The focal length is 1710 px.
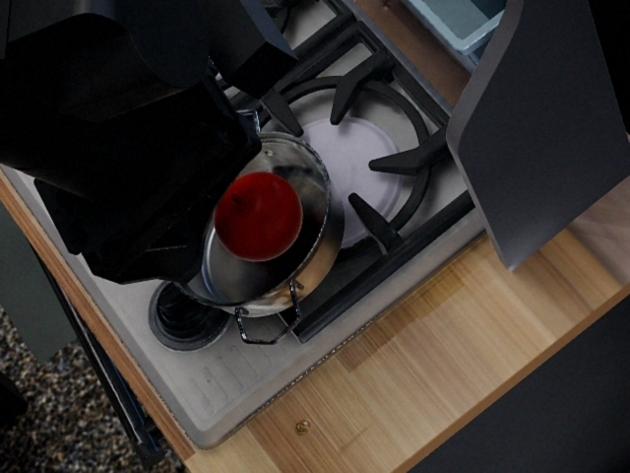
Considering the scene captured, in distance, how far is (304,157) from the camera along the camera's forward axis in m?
0.89

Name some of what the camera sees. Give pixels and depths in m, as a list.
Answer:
- red apple [246, 219]: 0.859 m

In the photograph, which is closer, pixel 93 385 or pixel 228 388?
pixel 228 388

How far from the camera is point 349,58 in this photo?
37.64 inches

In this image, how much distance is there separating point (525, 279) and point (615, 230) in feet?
0.17

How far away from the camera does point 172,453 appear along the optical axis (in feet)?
4.91

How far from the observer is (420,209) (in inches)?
35.47

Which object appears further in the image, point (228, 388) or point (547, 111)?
point (228, 388)

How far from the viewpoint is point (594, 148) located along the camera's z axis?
84.4 cm

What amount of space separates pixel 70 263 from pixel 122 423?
0.10 metres

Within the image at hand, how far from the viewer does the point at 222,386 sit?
0.89 meters

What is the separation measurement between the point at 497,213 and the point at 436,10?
0.13 metres

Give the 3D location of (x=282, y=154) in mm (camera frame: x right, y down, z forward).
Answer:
(-17, -43, 900)

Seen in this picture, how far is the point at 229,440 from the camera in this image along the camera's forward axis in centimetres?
89.0

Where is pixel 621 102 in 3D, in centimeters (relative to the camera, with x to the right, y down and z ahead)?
(25.8, -11.2, 143.3)

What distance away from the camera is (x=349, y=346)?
893 millimetres

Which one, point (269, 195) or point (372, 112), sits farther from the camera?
point (372, 112)

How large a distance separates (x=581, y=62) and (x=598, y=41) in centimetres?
1.2
